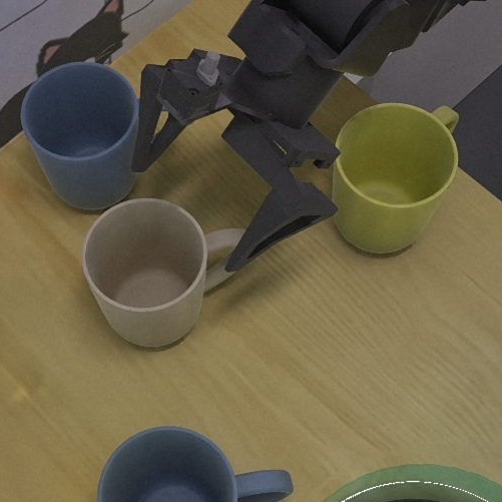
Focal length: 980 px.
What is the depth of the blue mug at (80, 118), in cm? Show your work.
Physical span ≈ 11.5 cm
Opposite edges: (80, 62), (80, 208)
Apparent span = 208 - 62 = 146 px
Depth = focal length × physical span / apparent span = 980 × 11.5 / 146 = 77.2 cm
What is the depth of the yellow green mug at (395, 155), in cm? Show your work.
Physical span ≈ 11.4 cm
Opposite edges: (392, 251), (397, 103)
Apparent span = √((397 - 392)² + (251 - 103)²) = 148 px
Depth = focal length × physical span / apparent span = 980 × 11.4 / 148 = 75.5 cm
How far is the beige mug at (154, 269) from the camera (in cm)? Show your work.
Physical span ≈ 10.9 cm
Opposite edges: (128, 340), (178, 205)
Apparent span = √((178 - 128)² + (340 - 205)²) = 144 px
Depth = focal length × physical span / apparent span = 980 × 10.9 / 144 = 74.2 cm
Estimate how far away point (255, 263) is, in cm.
78.8
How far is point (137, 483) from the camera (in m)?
0.696
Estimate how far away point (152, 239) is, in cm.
74.6
